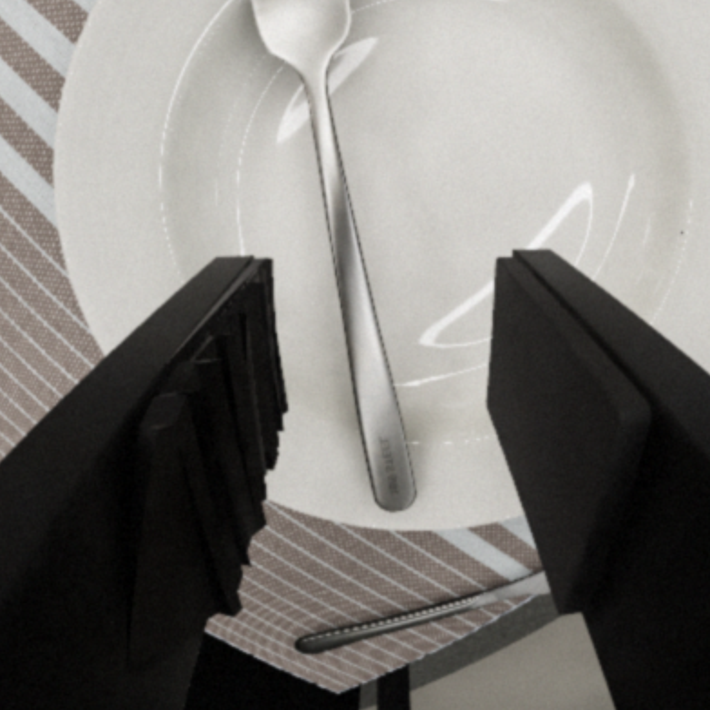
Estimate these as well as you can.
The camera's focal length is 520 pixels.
Q: Advance the TCP 3 centimetres along its approach direction: would it remain short of the silver fork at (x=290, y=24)?
A: Yes.
Q: Advance the TCP 11 centimetres along its approach direction: would it remain short of the silver steak knife?
A: No.
Q: Advance the TCP 5.7 centimetres along its approach direction: would it remain short of the point at (x=508, y=609)?
A: Yes.
Q: Advance the TCP 6.1 centimetres along its approach direction: would it remain short of the point at (x=8, y=428)?
A: Yes.
Q: how far is the point at (x=508, y=609) off the gripper line vertically in the hand cam
(in cm)
A: 19.6 centimetres down.
Q: What's the left-right separation from the fingertips to the silver steak knife, in cm?
A: 6.3 centimetres to the right.
Q: What's the sideways correction so the jaws line up with the silver fork, in cm?
A: 2.2 centimetres to the left.
